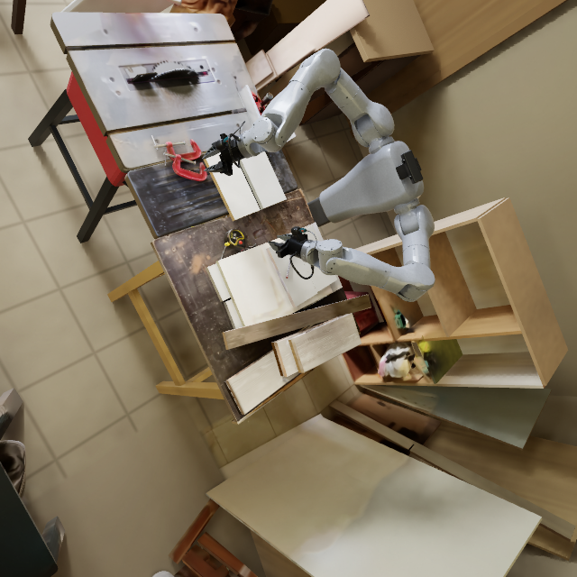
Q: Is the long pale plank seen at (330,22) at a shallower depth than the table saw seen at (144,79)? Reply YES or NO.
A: NO
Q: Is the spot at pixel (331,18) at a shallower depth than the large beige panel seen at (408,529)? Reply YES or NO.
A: NO
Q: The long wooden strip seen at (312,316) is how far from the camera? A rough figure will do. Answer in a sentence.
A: The long wooden strip seen at (312,316) lies at roughly 1.6 meters from the camera.
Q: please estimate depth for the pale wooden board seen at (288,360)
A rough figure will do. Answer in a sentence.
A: The scene depth at the pale wooden board seen at (288,360) is 1.5 meters.
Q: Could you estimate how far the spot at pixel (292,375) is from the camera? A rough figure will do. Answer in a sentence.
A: Seen from the camera, the spot at pixel (292,375) lies at a depth of 1.5 meters.
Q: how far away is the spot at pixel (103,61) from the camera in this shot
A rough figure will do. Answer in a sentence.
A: From the lens, the spot at pixel (103,61) is about 1.3 meters away.
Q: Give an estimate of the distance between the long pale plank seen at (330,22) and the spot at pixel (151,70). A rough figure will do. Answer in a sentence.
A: As the crow flies, the long pale plank seen at (330,22) to the spot at pixel (151,70) is 1.2 meters.
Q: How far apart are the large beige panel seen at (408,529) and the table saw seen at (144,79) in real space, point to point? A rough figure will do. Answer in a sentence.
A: From the large beige panel seen at (408,529) to the table saw seen at (144,79) it is 1.9 meters.
